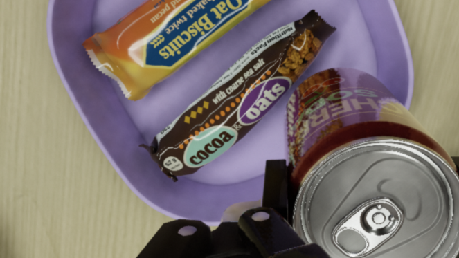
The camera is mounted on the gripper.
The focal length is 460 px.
Input: Which way, up or down in the wrist camera picture, should the jaws move so they point straight at the snack bar at [275, 74]?
Output: Up.
Input: If the gripper moves 0.2m in the direction it points, is it still short of the orange granola bar at [154, 37], or not?
Output: No.
Input: For the snack bar at [275, 74], what's the left/right correction for the gripper? A rough figure will do.
Output: Left: 0.03m.
Input: Is the gripper going to be short of the snack bar at [275, 74] even after moving 0.06m in the direction it points?
Output: Yes.
